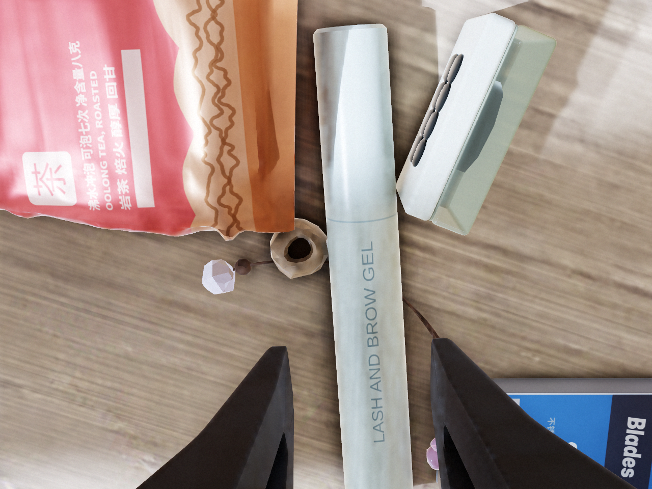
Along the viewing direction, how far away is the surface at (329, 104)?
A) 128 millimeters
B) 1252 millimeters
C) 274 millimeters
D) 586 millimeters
A

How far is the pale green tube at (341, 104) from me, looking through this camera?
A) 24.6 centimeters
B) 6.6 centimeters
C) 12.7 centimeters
C

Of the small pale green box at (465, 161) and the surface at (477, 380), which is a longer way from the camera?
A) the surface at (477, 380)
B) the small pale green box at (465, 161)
B

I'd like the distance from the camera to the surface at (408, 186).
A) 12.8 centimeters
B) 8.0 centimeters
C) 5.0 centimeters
A

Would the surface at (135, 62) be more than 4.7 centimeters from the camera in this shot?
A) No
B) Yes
B

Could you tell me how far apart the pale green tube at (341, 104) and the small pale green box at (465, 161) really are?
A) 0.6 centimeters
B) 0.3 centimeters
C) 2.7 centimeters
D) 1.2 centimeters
C

